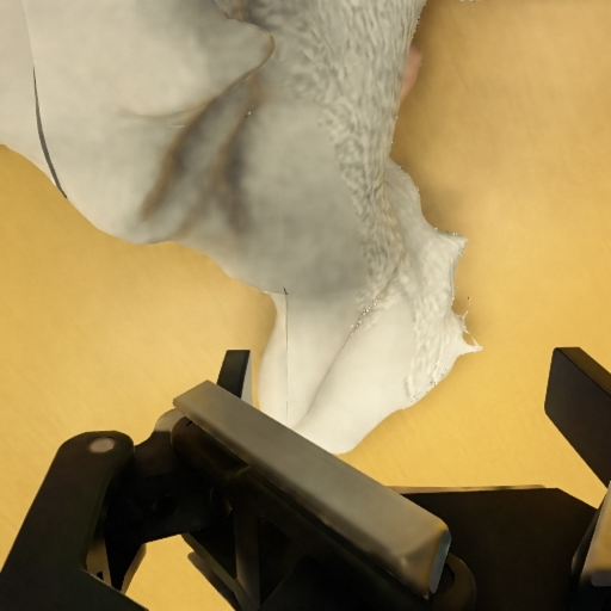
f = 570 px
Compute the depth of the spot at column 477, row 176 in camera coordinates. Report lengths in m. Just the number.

0.231

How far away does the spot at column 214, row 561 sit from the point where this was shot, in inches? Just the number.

4.4

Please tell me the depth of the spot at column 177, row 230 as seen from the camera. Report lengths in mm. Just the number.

143

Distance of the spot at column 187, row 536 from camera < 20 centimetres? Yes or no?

yes

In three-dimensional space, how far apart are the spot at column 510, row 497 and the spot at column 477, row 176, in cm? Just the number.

16.2

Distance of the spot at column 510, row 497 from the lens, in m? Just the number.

0.098

